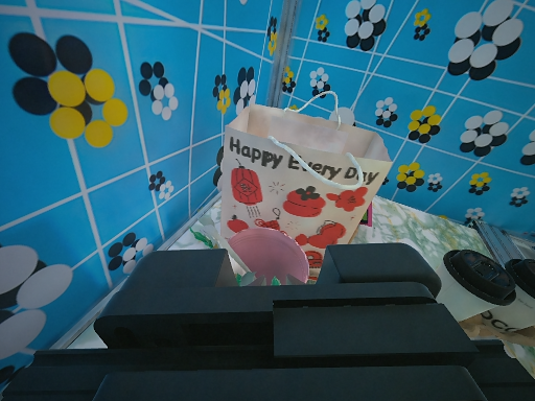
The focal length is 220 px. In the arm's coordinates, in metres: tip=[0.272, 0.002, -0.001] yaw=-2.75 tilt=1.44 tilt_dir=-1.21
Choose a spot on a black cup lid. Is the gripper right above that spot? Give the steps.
Black cup lid: pixel (499, 289)
Spot straight below the gripper: (270, 295)
Gap right in the picture ≈ 0.323 m
Gap up in the picture ≈ 0.068 m
Picture right, in the arm's axes = (cos(yaw), sin(yaw)) = (cos(-2.75), sin(-2.75)) = (-0.924, -0.382)
Picture up, in the arm's axes = (-sin(yaw), cos(yaw)) = (0.382, -0.924)
Move = gap right × picture right + gap up × picture up = 0.323 × (-0.924, -0.382) + 0.068 × (0.382, -0.924) = (-0.272, -0.186) m
New position = tip + move = (0.272, 0.002) + (-0.272, -0.186) = (0.000, -0.184) m
Length of the move = √((-0.272)² + (-0.186)²) = 0.330 m
Lined up (within 0.02 m)? 0.330 ≥ 0.02, so no
